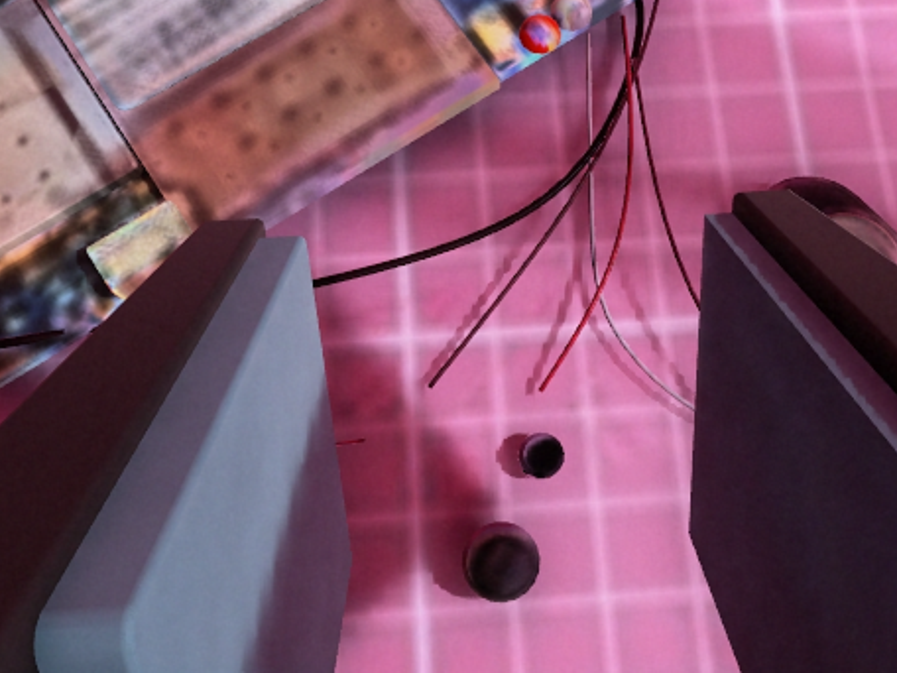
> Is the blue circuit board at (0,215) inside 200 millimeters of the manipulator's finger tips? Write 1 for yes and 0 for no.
1
